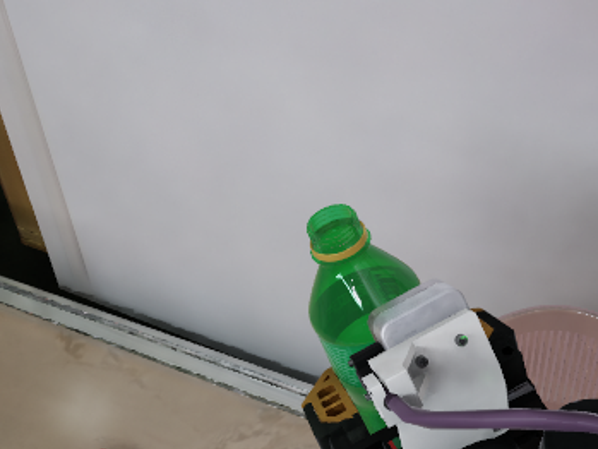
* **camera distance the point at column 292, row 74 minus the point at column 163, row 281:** -12.5 inches
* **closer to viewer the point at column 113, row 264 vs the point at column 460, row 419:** the point at column 460, row 419
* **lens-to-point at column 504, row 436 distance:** 16.7 inches
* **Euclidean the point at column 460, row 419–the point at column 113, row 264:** 35.3 inches
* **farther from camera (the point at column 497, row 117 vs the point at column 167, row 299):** the point at column 167, row 299
